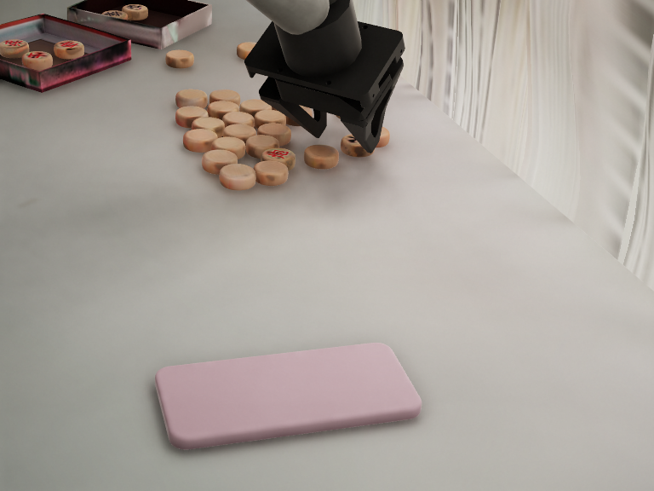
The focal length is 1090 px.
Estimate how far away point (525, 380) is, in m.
0.61
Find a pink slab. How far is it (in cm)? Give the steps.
Position in the image: (254, 393)
Opposite edges: (161, 410), (407, 377)
Size in pixels = sqrt((407 - 161)^2 + (410 - 377)^2) = 248 px
Actual size: about 13.4 cm
Depth = focal length * actual size / size in pixels = 1090 * 13.4 / 248 = 58.9 cm
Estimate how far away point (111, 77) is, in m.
0.99
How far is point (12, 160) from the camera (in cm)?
82.4
